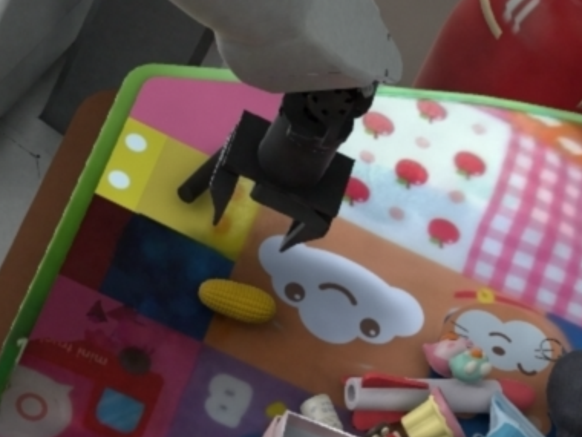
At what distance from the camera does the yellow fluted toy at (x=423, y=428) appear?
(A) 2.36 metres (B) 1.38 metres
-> A
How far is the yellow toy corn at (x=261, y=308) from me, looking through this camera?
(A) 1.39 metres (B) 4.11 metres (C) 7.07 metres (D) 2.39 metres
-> D
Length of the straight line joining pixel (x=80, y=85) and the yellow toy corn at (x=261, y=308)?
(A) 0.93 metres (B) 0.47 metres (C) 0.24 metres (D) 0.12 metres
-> B
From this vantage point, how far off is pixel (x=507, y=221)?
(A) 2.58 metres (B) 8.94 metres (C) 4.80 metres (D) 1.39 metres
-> A
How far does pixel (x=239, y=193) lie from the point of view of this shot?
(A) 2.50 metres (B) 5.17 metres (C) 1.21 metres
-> A
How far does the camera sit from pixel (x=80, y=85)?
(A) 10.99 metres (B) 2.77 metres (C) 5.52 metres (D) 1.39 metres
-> B
